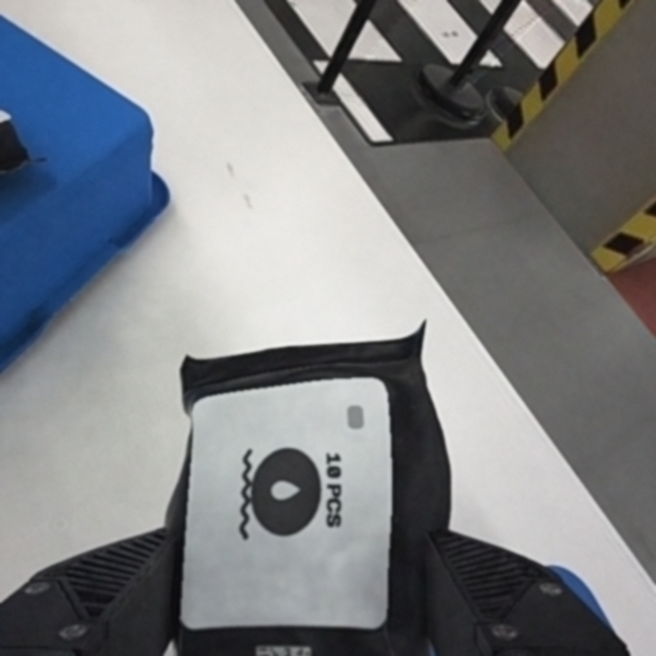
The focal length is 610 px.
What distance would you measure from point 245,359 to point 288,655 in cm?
9.3

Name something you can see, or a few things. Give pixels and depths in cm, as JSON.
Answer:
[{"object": "black packet", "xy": [292, 572], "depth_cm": 14.9}]

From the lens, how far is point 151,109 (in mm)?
517

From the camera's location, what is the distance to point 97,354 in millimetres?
372

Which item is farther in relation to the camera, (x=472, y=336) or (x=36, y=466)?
(x=472, y=336)

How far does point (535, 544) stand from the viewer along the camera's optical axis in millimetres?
437

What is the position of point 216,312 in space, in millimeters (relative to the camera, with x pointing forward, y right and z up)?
(428, -78, 11)

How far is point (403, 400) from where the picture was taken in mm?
174

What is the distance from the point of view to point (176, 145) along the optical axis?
0.506m

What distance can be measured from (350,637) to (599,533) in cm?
39.2

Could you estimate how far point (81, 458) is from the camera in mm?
333

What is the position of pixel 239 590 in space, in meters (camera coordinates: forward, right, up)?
(0.149, -0.022, -0.064)

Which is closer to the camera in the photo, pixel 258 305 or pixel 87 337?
pixel 87 337

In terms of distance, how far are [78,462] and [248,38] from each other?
1.632 ft

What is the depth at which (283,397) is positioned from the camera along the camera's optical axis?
0.175m

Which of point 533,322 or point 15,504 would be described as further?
point 533,322

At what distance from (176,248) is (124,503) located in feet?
0.628

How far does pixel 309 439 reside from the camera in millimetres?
166
